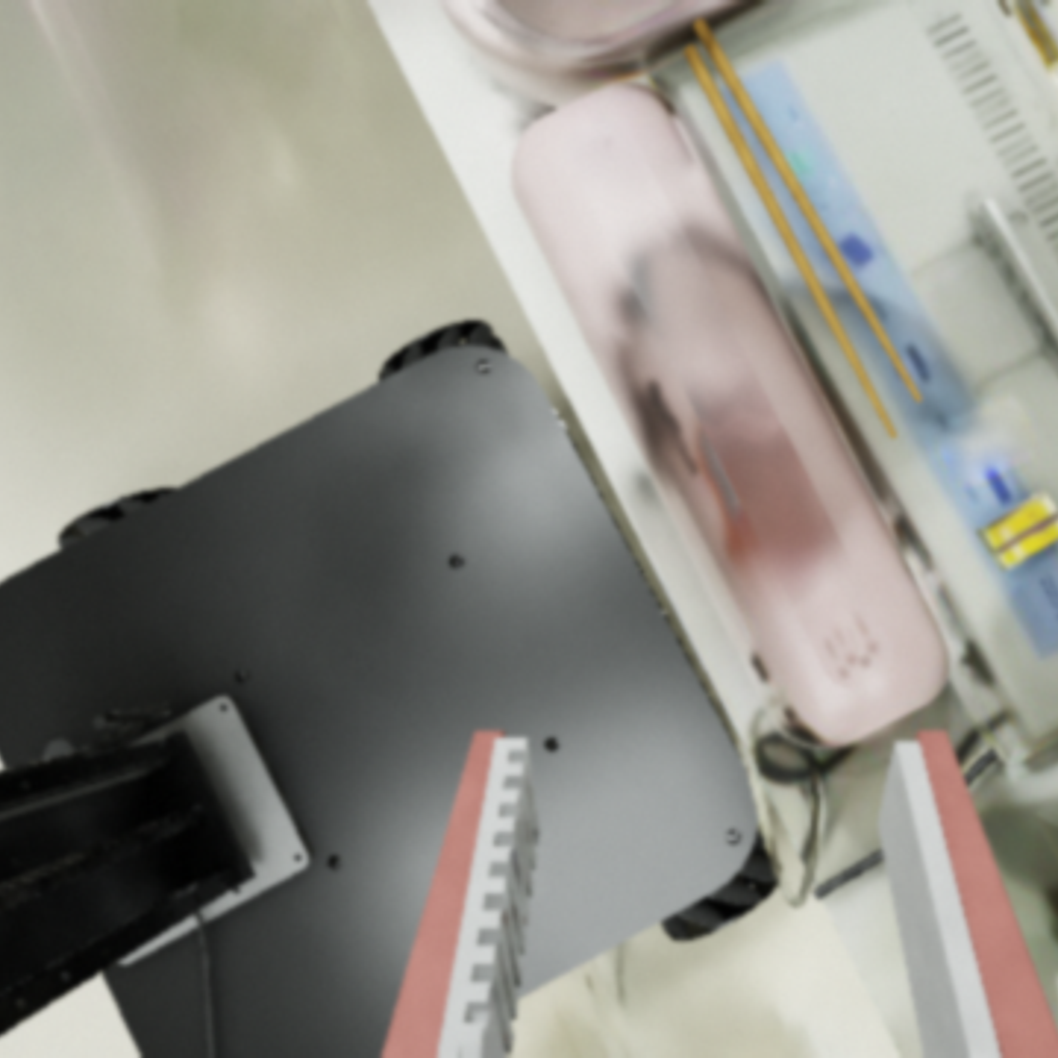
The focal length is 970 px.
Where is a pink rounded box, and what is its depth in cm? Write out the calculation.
Position in the image: (642, 321)
Opposite edges: (571, 103), (882, 725)
Span in the image = sqrt((882 - 571)**2 + (725 - 103)**2) = 695 px
Physical span ~ 32.7 cm
Depth = focal length * physical span / span in the image = 970 * 32.7 / 695 = 45.6 cm
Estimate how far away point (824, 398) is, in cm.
47.9
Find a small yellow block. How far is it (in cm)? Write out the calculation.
Position in the image: (1021, 542)
Opposite edges: (990, 552), (1056, 508)
Span in the image = sqrt((1056 - 990)**2 + (552 - 508)**2) = 79 px
Physical span ~ 3.7 cm
Depth = focal length * physical span / span in the image = 970 * 3.7 / 79 = 45.4 cm
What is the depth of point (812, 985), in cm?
115.2
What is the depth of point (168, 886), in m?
0.779
